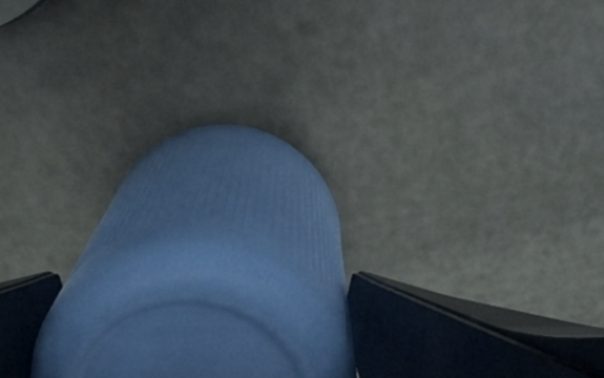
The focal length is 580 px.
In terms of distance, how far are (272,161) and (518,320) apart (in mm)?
100

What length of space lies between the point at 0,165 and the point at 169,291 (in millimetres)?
131

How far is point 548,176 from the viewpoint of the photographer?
0.211 m

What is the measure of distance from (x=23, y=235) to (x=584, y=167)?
19.3cm

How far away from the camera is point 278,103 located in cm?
19.5

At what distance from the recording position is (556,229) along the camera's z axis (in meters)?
0.216

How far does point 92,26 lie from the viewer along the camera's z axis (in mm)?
182

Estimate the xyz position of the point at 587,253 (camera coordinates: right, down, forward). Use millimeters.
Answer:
(100, 24, 220)

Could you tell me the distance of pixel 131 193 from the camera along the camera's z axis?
136mm

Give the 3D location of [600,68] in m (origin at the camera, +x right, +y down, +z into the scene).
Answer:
(0.094, -0.038, 0.205)

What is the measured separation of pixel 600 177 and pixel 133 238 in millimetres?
175

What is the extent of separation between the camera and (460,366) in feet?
0.237

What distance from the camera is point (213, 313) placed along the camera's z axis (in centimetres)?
9.0

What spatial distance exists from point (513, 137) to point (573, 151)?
21mm

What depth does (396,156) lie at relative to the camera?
0.203m

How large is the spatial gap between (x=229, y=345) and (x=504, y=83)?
5.79 inches

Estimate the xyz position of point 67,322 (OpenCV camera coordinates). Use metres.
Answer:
(-0.038, 0.021, 0.088)

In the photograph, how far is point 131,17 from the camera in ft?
0.601
